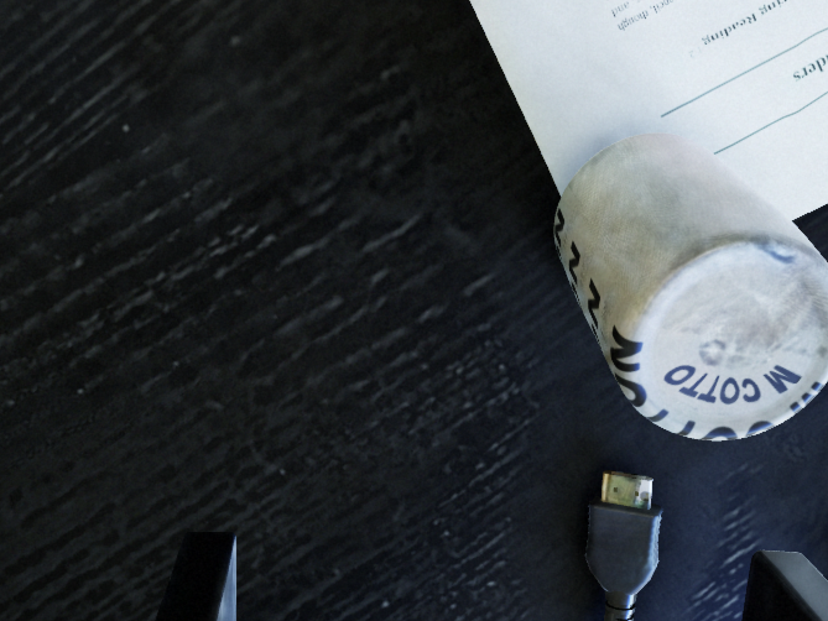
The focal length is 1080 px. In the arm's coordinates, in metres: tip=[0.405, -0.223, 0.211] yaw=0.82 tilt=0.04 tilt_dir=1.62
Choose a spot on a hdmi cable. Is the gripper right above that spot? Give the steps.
Hdmi cable: at (621, 567)
Going straight down, the gripper lands at: (409, 370)
Offset right in the picture: about 0.063 m
Offset up in the picture: about -0.055 m
Picture right, in the arm's axes = (cos(yaw), sin(yaw)) = (cos(0.82), sin(0.82)) = (0.682, 0.731)
Picture up, in the arm's axes = (-sin(yaw), cos(yaw)) = (-0.731, 0.682)
Move = offset right * picture right + offset up * picture up = 0.063 * (0.682, 0.731) + (-0.055) * (-0.731, 0.682) = (0.083, 0.009) m
Goal = tip + move = (0.405, -0.223) + (0.083, 0.009) = (0.488, -0.214) m
Distance to move = sqrt(0.083^2 + 0.009^2) = 0.083 m
Lined up (within 0.02 m)? 0.083 >= 0.02, so no
